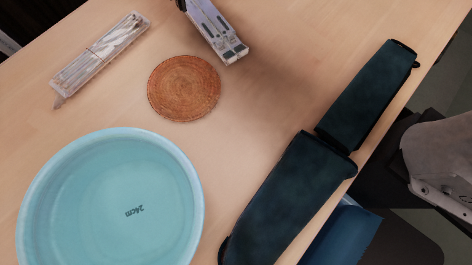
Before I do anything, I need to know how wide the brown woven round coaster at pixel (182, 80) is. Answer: around 151 mm
